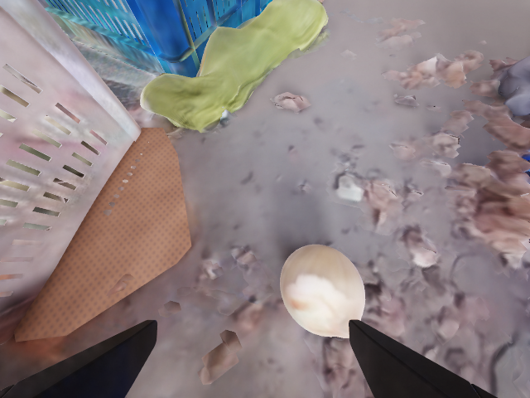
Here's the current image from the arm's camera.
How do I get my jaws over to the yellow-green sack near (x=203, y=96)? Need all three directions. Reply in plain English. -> 0.099 metres to the left, 0.246 metres up and 0.182 metres forward, relative to the hand.
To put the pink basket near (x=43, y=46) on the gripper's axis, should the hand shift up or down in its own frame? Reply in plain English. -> In the end effector's frame, the vertical direction toward the pink basket near (x=43, y=46) is up.
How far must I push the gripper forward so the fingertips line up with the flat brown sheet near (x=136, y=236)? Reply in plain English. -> Close to 0.148 metres.
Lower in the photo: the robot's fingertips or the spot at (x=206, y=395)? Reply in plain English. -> In the photo, the spot at (x=206, y=395) appears lower than the robot's fingertips.
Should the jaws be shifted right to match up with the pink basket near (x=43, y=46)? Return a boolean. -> false
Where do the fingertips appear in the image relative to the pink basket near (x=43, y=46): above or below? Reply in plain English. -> In the image, the fingertips are below the pink basket near (x=43, y=46).
